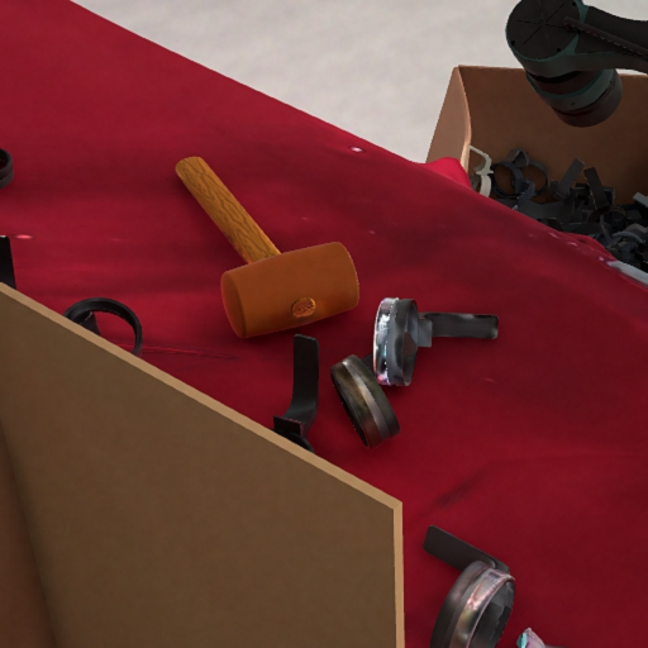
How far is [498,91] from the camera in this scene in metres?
2.323

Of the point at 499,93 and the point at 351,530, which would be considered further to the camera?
the point at 499,93

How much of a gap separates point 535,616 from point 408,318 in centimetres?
30.3

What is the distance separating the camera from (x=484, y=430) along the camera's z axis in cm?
103.4

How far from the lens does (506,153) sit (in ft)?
7.847

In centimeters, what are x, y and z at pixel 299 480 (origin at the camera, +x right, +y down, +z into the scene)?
(-0.8, 5.0, 42.2)

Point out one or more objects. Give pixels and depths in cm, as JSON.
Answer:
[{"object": "orange mallet", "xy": [309, 280], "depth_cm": 111.5}, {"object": "dark grey collar", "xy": [303, 404], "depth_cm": 103.1}]

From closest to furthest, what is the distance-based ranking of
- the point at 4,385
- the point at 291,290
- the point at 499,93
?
the point at 4,385
the point at 291,290
the point at 499,93

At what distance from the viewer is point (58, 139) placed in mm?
1452

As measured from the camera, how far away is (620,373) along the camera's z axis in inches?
42.57

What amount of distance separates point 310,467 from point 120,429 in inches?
3.98

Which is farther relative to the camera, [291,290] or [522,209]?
[522,209]

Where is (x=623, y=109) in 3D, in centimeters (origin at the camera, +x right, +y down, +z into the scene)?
(52.5, -37.6, 230.2)

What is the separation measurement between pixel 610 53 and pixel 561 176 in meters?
1.476

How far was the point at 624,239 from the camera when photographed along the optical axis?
86.01 inches

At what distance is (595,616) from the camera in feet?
2.883

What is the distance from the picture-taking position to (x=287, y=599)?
1.525ft

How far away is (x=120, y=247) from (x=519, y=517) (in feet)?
1.671
